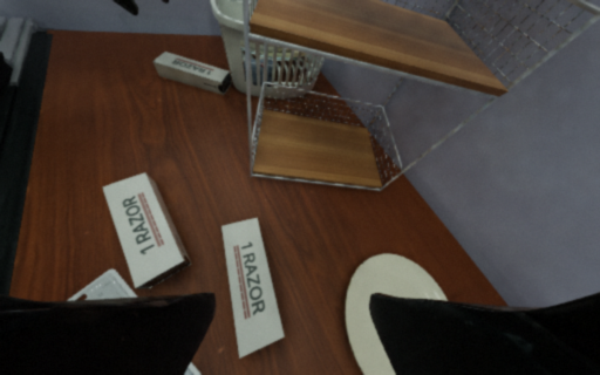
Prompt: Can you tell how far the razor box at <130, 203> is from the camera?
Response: 261 mm.

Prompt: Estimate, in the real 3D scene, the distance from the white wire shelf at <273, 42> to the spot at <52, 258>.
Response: 399 mm.

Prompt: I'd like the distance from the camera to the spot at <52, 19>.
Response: 463 mm.

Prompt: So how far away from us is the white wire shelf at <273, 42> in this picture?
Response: 168 mm.

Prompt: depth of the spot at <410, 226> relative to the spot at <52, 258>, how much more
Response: 147 mm.

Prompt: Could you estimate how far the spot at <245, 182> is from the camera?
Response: 356 mm.

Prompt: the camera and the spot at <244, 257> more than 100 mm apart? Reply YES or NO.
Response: YES.

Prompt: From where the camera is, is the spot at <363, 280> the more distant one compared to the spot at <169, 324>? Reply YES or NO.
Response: YES.

